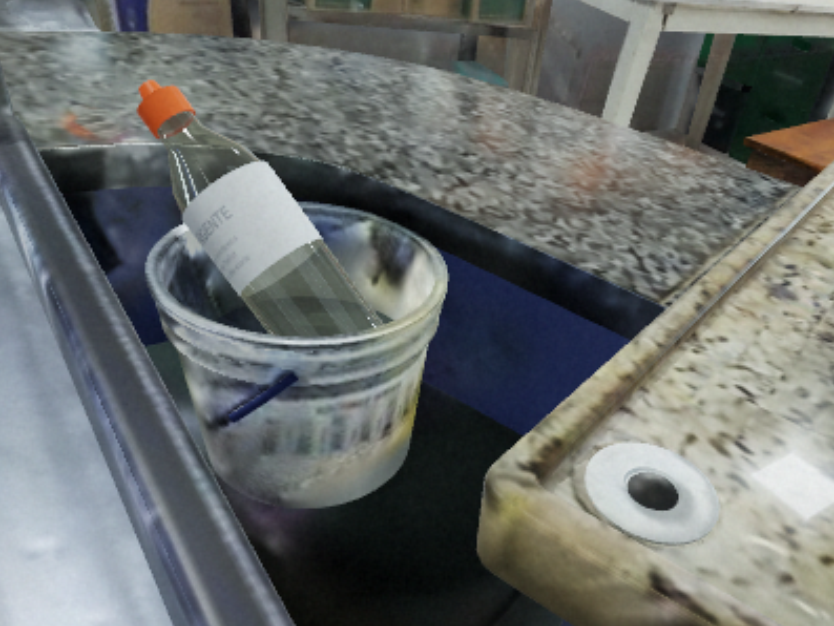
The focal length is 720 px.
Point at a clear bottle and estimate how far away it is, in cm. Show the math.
Pixel: (276, 236)
Opposite edges: (216, 266), (298, 205)
Span in pixels = √((298 − 216)² + (266 − 205)²) = 102 px
Real span ≈ 5.6 cm
Depth = focal length × real span ÷ span in pixels = 720 × 5.6 ÷ 102 = 39.5 cm
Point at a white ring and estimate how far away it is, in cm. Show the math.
Pixel: (673, 490)
Opposite edges: (588, 462), (713, 525)
Span in pixels = √((713 − 588)² + (525 − 462)²) = 140 px
Real span ≈ 5.0 cm
Depth = focal length × real span ÷ span in pixels = 720 × 5.0 ÷ 140 = 25.7 cm
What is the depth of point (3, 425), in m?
0.255
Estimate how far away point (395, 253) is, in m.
0.463
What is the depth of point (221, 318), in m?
0.461
